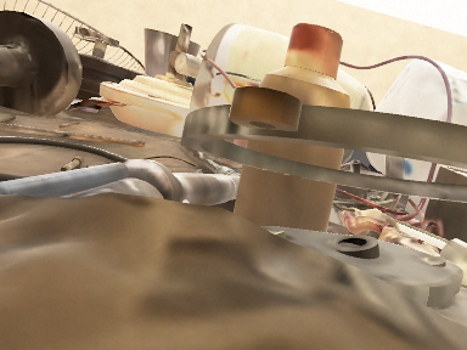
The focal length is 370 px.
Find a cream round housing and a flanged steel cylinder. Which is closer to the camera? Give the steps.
Cream round housing: pixel (166, 117), depth: about 42.1 cm
Flanged steel cylinder: pixel (46, 83), depth: about 34.5 cm
Depths: 34.5 < 42.1
Closer to the camera: flanged steel cylinder
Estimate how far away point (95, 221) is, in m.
0.063
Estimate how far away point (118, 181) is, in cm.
10.8
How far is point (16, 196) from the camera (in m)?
0.072
